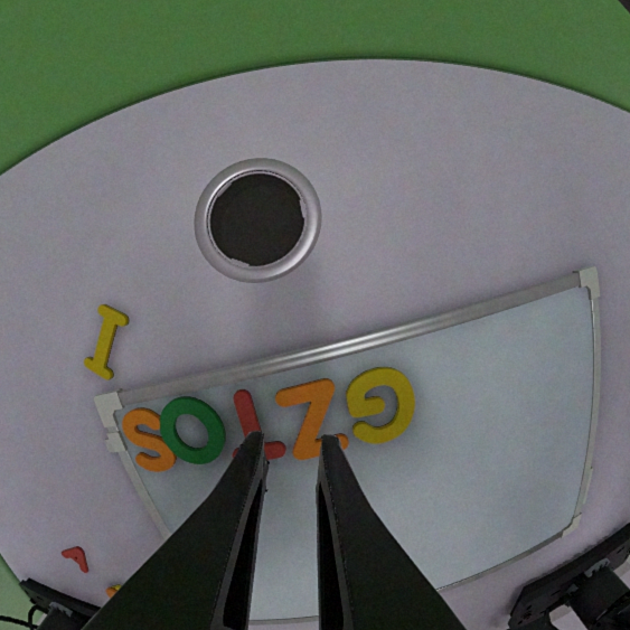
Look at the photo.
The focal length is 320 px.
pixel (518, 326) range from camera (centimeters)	16.3
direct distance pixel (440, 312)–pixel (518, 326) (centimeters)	5.5
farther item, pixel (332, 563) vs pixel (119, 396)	pixel (119, 396)
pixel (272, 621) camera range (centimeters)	18.4
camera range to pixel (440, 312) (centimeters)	16.3
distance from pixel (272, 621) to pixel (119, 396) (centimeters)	23.7
